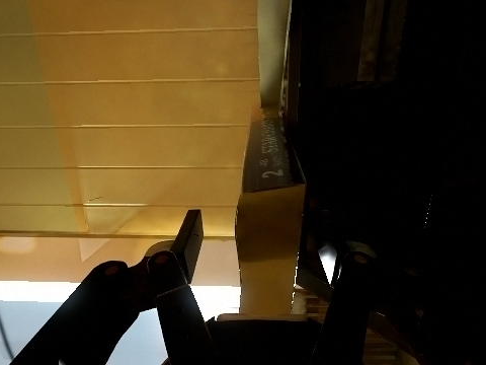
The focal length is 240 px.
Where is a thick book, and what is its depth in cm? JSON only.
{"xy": [266, 284], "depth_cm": 12.8}
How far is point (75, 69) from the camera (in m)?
0.447
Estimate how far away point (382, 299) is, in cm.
9.7
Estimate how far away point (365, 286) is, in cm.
8.6
